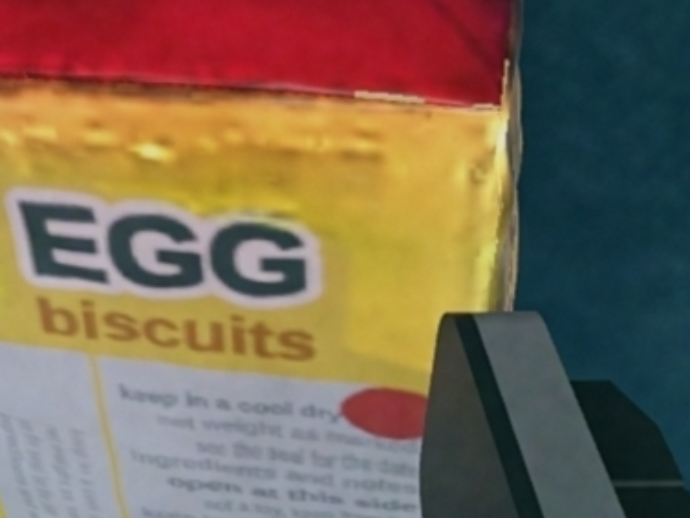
[request] Distance of the surface at (326,279) from the lens? Report lengths in centimeters. No need to be exact.
[reply] 21 cm
[request] How far from the camera would you say the surface at (445,204) is? Report lengths in centimeters. No need to be exact.
[reply] 20 cm
[request] Is the surface at (330,387) nearer the camera than the surface at (83,110), or is it the reverse?
[reply] The surface at (83,110)
[request] Estimate depth: the surface at (253,290). Report lengths in centimeters. No need to be exact.
[reply] 21 cm
[request] depth from camera for the surface at (43,105)
Report lengths in centimeters. No need to be exact.
[reply] 19 cm
[request] I want to know how far the surface at (507,156) is from the camera. Report lengths in centimeters. No need to be exact.
[reply] 20 cm
